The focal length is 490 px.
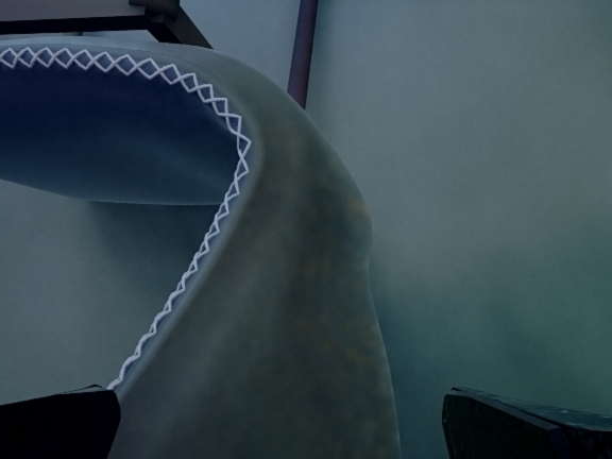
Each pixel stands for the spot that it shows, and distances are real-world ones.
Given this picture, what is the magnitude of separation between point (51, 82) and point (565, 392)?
24.32 inches

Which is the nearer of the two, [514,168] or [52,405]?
[52,405]

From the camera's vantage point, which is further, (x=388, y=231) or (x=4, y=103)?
(x=388, y=231)

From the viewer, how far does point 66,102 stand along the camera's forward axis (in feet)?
0.933

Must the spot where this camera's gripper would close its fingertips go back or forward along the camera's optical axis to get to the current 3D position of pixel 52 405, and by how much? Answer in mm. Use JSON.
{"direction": "back", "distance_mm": 27}

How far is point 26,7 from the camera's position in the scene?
11.98 inches

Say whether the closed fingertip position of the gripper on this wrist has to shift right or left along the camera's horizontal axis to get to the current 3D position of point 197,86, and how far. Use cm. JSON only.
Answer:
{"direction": "left", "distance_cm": 4.6}

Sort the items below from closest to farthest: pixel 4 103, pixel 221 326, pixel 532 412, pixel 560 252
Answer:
pixel 532 412 → pixel 221 326 → pixel 4 103 → pixel 560 252

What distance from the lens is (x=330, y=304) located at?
0.281m

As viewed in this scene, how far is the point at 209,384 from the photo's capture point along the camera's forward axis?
20.6cm

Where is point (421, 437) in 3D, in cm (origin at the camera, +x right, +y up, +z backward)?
(14.4, -25.9, -60.7)

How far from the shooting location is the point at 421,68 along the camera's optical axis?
0.635 meters

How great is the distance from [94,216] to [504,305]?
0.562 meters

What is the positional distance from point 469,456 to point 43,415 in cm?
8.9

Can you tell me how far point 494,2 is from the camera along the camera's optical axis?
2.053ft

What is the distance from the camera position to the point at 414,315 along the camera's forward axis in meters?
0.617

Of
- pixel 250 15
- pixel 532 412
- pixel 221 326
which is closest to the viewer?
pixel 532 412

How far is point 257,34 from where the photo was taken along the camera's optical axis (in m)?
0.671

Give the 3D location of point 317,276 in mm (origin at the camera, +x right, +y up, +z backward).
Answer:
(6, -26, -269)

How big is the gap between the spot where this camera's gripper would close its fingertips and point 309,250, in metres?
0.138

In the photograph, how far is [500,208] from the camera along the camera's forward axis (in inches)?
23.97

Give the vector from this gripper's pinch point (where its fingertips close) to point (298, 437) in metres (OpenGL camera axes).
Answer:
(0.004, -0.063, -0.116)

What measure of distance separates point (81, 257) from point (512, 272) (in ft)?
1.899

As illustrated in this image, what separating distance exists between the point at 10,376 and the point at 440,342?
0.596 m

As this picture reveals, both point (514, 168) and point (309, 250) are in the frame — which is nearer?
point (309, 250)

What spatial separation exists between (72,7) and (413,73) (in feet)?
1.468

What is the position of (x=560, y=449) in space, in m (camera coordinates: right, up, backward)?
(0.036, -0.031, -0.068)
